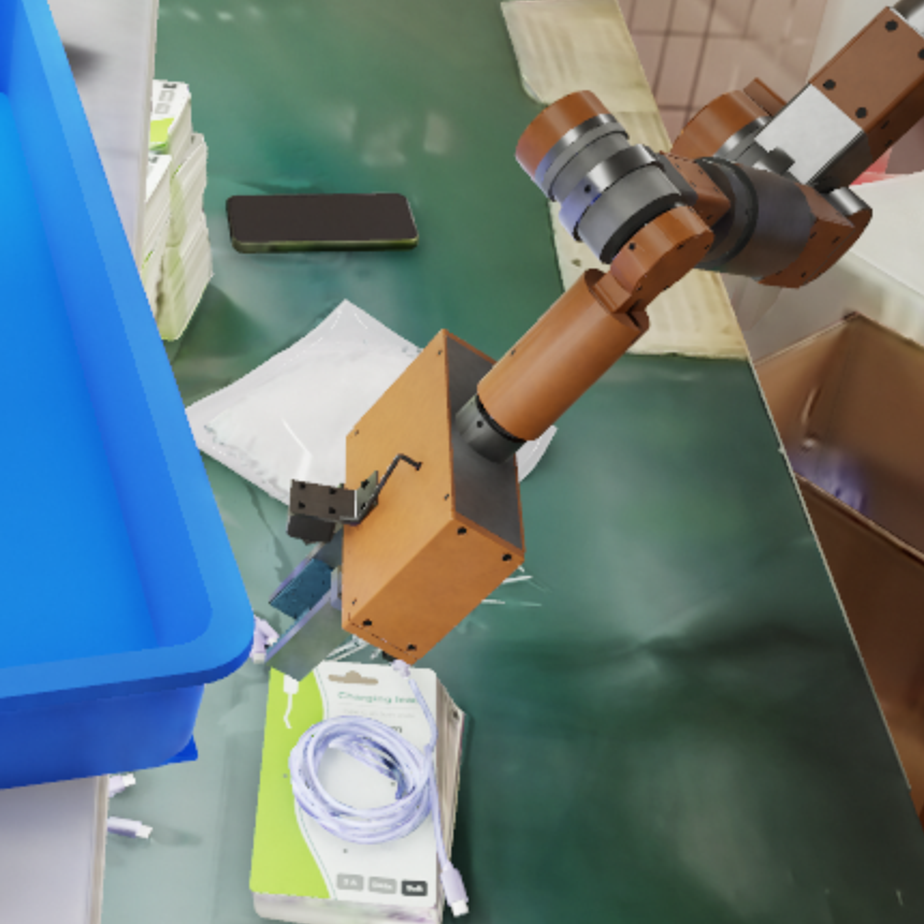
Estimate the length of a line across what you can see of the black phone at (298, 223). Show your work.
Real size ≈ 15.7 cm
Edges: (228, 223), (414, 223)
Apparent size = 414 - 228 = 186 px
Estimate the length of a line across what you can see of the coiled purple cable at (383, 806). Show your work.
Real size ≈ 7.3 cm
Edges: (313, 819), (438, 797)
Apparent size = √((438 - 313)² + (819 - 797)²) = 127 px
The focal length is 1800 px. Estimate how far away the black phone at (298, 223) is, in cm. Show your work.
Depth = focal length × real size / apparent size = 1800 × 15.7 / 186 = 151.9 cm
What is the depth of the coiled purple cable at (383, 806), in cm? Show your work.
Depth = focal length × real size / apparent size = 1800 × 7.3 / 127 = 103.5 cm
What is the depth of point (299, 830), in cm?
99.5
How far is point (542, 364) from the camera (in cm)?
84.4
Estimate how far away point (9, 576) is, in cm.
53.5
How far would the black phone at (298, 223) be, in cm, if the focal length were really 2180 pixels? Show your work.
Depth = focal length × real size / apparent size = 2180 × 15.7 / 186 = 184.0 cm
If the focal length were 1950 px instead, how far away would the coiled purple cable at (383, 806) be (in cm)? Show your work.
Depth = focal length × real size / apparent size = 1950 × 7.3 / 127 = 112.1 cm
